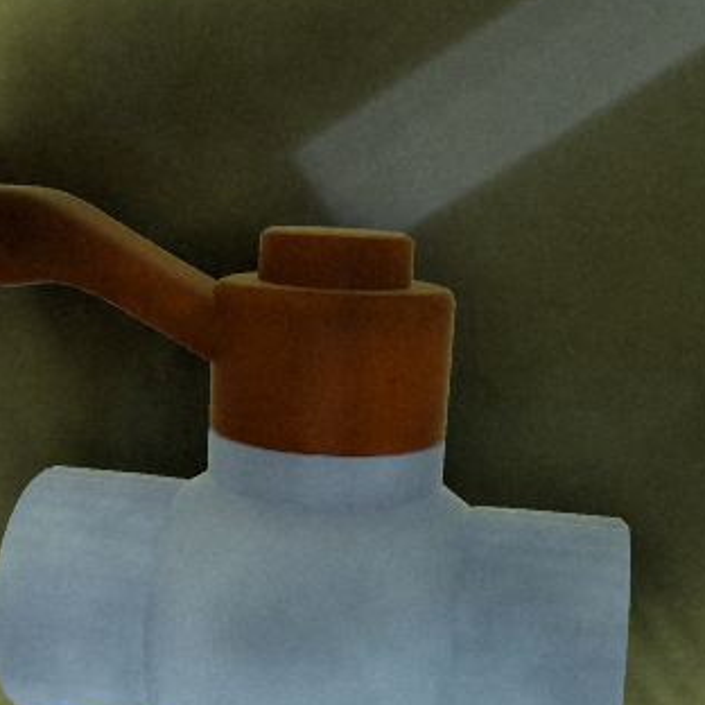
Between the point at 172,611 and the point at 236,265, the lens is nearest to the point at 172,611.
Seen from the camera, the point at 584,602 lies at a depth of 143 millimeters.
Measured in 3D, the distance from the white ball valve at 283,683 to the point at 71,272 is 51 millimeters.
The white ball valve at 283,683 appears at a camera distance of 139 millimeters.
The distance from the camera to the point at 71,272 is 151 millimeters.
